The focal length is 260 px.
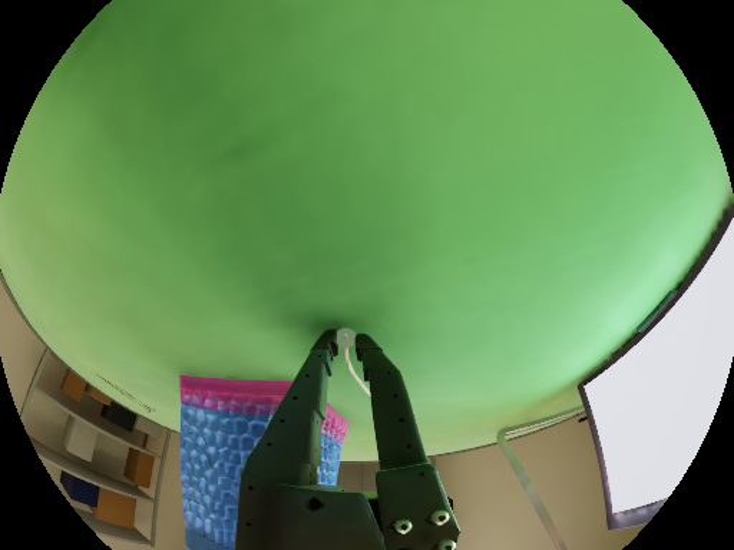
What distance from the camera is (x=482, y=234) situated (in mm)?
79

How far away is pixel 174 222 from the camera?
6.9 centimetres

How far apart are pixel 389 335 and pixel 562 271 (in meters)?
0.09

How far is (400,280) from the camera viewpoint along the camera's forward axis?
0.311ft

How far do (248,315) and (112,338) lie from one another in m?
0.18

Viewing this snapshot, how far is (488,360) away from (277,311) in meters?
0.13

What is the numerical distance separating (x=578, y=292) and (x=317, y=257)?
0.429 feet

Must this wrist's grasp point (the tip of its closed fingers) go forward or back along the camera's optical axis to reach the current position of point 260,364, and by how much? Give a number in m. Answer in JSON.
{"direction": "forward", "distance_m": 0.035}

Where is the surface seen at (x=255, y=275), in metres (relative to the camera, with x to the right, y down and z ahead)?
(-0.041, 0.000, 0.090)

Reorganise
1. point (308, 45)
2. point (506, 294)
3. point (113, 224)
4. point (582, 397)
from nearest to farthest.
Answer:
point (308, 45) < point (113, 224) < point (506, 294) < point (582, 397)

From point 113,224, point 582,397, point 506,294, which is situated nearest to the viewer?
point 113,224

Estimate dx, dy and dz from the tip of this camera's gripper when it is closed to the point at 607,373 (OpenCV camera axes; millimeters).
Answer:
(254, 79, 63)

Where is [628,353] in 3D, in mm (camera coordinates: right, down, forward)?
(261, 78, 154)

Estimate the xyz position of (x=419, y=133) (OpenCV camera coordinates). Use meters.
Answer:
(0.012, -0.034, 0.054)

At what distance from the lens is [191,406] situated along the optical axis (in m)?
0.17

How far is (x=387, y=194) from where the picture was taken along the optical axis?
6.8cm

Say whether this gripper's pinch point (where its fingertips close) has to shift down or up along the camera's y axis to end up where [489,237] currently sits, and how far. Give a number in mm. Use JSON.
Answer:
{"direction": "up", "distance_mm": 39}

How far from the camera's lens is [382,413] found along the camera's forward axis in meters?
0.08

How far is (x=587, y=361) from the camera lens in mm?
179

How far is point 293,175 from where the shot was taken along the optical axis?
62mm

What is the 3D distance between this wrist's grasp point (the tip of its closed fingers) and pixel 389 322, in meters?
0.008

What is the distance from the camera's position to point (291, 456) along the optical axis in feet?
0.22

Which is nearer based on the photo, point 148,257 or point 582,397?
point 148,257

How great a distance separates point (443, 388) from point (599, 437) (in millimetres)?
216

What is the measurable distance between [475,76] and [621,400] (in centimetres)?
30.9

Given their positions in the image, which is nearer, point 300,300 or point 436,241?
point 436,241

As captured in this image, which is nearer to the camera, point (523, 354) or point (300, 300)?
point (300, 300)
